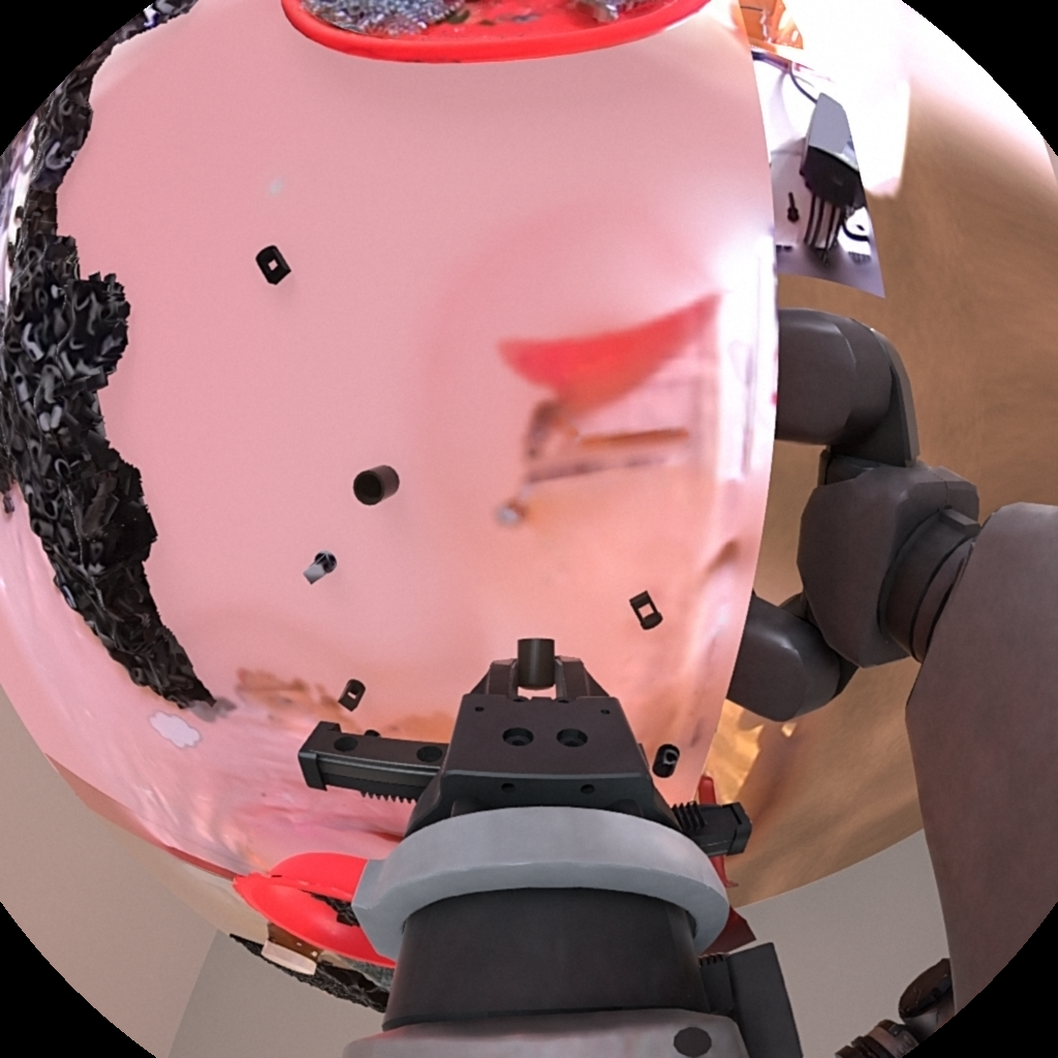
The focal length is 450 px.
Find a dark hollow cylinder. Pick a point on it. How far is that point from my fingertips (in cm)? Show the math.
Where the fingertips would meet: at (535, 661), depth ~ 17.4 cm
Dark hollow cylinder: at (533, 653), depth ~ 16.2 cm
Forward = object depth - fingertip depth = 16.2 - 17.4 = -1.2 cm
Right of the fingertips ~ -0.1 cm
Down from the fingertips ~ -0.7 cm
Straight-line distance = sqrt(forward**2 + right**2 + down**2) = sqrt((-1.2)**2 + (-0.1)**2 + (-0.7)**2) = 1.4 cm
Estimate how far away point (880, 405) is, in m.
0.21
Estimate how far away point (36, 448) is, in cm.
14.5
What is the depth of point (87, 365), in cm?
14.6
